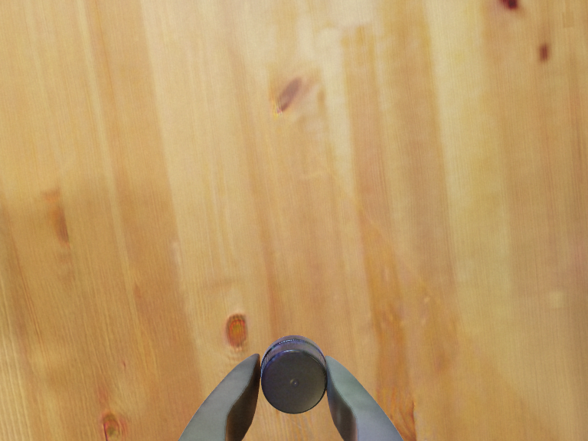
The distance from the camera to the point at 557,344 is 26.0 centimetres.
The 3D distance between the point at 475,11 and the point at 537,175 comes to 15.0 centimetres.
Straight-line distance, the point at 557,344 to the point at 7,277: 48.9 centimetres.
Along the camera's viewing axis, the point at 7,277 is 24.7 centimetres out.
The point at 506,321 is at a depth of 25.8 centimetres.
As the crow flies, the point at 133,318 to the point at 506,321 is 33.1 centimetres.
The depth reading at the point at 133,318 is 25.1 centimetres.
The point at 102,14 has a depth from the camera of 23.7 centimetres.
